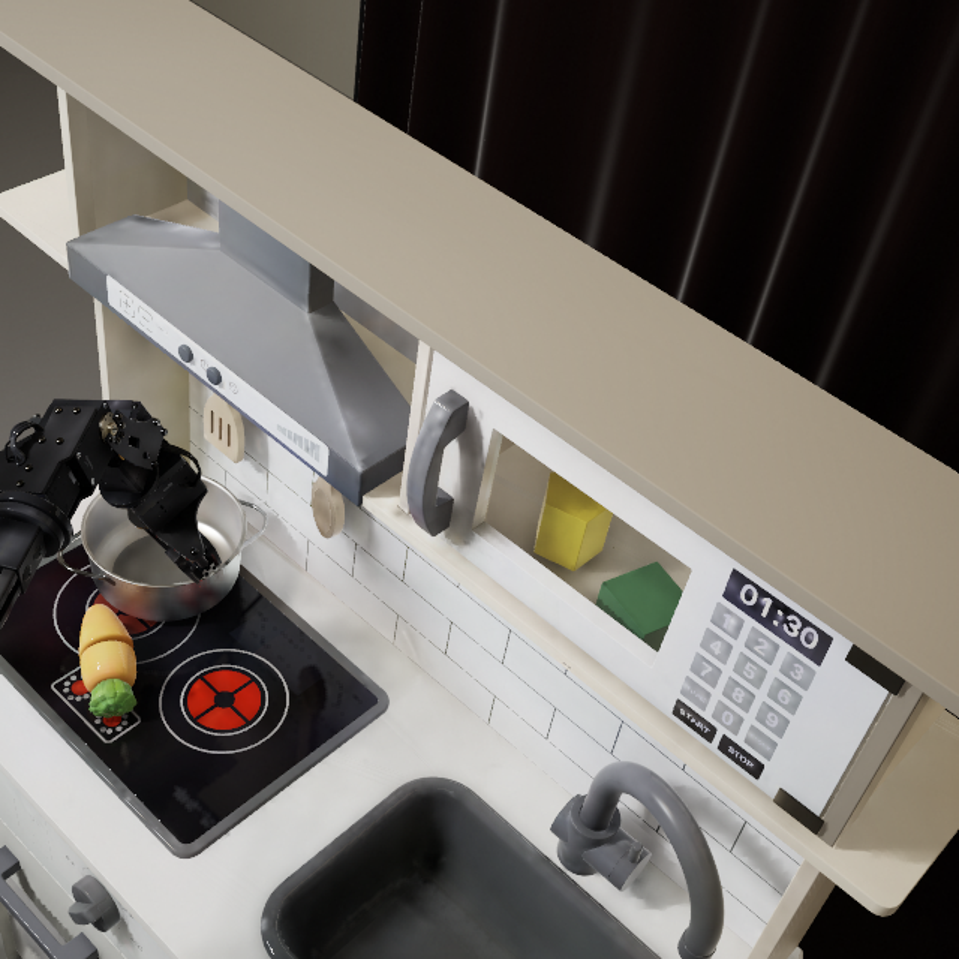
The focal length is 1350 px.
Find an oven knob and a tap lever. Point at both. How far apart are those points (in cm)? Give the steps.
Oven knob: at (90, 908), depth ≈ 89.4 cm
Tap lever: at (633, 871), depth ≈ 87.0 cm
Difference across the image ≈ 35.8 cm
Depth difference = 89.4 − 87.0 = 2.4 cm
Straight-line distance = √(difference across the image² + depth difference²) = √(35.8² + 2.4²) = 35.9 cm
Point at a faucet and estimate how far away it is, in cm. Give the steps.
Pixel: (607, 847)
Opposite edges: (558, 813), (620, 859)
Span in the image = √((620 − 558)² + (859 − 813)²) = 77 px
Actual span ≈ 5.0 cm
Distance = focal length × actual span ÷ span in the image = 1350 × 5.0 ÷ 77 = 87.7 cm
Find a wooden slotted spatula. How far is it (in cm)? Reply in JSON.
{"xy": [216, 429], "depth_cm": 101.3}
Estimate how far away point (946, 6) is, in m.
1.299
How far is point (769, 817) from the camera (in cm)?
64.5
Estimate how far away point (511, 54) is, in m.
1.609
